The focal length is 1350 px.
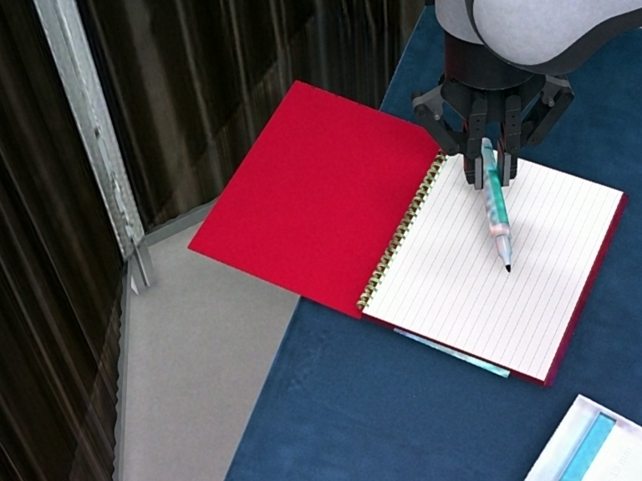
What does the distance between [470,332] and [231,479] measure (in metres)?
0.231

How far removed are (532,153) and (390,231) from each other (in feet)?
0.515

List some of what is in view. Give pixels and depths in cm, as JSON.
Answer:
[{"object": "red spiral notebook", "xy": [319, 200], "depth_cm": 121.5}, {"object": "teal marker", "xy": [498, 218], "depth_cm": 111.7}]

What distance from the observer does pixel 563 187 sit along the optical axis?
3.942ft

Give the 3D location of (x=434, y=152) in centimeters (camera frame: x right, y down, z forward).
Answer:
(10.4, -8.1, 124.0)

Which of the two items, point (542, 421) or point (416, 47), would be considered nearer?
point (542, 421)

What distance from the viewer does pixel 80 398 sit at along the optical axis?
1.601 m

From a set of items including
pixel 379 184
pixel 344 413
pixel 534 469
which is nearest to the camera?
pixel 534 469

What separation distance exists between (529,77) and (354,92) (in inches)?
37.56

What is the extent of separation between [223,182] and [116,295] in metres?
0.232

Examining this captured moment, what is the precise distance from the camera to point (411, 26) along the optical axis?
1932 millimetres

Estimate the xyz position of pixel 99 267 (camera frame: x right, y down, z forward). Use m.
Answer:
(-0.290, 0.036, 1.774)

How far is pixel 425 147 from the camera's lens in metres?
1.244

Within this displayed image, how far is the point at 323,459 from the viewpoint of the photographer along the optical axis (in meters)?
1.083

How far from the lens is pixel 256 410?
111.1 centimetres

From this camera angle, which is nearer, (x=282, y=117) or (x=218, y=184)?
(x=282, y=117)

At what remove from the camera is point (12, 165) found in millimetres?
1360

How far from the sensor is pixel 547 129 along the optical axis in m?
1.098
